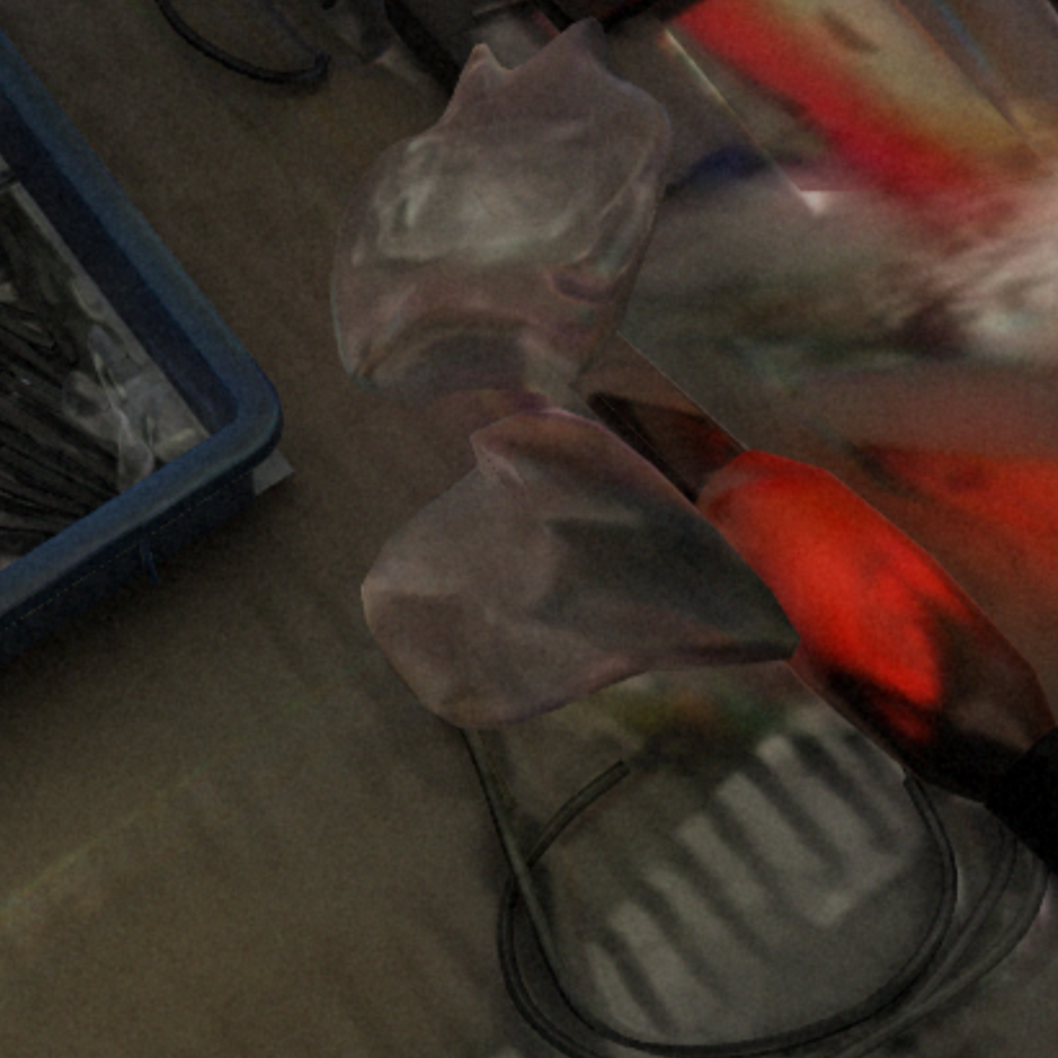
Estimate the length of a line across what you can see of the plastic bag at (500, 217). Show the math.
True span ≈ 15.1 cm
Edge pixels: (438, 399), (565, 28)
Apparent span = √((565 − 438)² + (399 − 28)²) = 392 px
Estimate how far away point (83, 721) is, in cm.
95.2
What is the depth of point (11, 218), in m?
1.047
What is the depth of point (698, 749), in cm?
94.2
